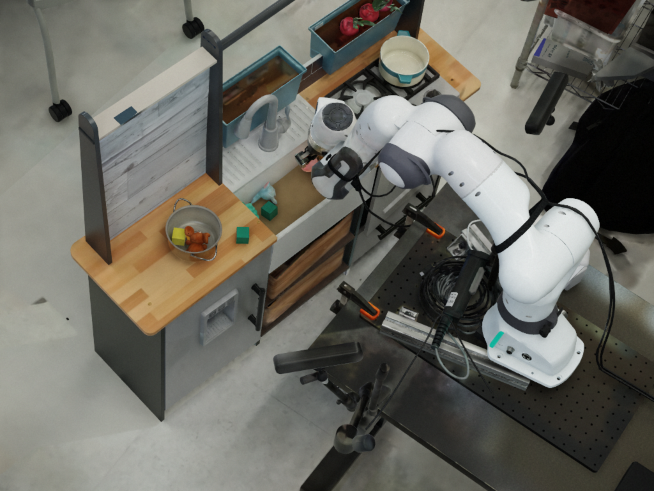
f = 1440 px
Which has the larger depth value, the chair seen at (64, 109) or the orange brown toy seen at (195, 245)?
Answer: Probably the chair.
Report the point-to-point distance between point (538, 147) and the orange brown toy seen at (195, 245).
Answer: That's roughly 1.40 m.
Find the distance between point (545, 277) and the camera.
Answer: 2.75 m from the camera.
